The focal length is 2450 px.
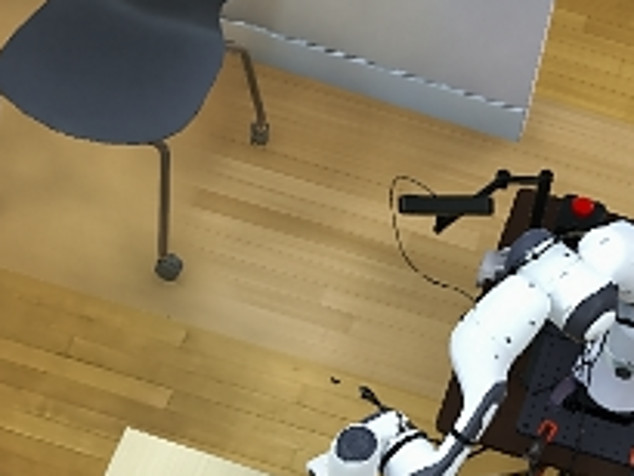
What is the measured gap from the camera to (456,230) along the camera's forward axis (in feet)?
19.36

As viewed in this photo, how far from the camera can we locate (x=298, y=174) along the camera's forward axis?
5.97 meters

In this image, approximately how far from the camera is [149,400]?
550.8cm

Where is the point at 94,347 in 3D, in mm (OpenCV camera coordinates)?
(-503, 249, 5586)

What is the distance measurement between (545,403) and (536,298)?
0.66 meters

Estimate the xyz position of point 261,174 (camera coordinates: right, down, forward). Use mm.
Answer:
(-133, -152, 5957)

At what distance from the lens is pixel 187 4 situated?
5657 mm

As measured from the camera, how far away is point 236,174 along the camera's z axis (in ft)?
19.52

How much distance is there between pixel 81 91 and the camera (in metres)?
5.50

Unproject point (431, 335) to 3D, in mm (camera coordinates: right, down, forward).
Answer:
(265, 226, 5694)

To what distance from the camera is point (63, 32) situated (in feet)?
18.52

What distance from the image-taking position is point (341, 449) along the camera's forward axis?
404.4 cm

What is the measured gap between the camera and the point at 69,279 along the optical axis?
5.70 meters

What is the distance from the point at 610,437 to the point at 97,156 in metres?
1.80
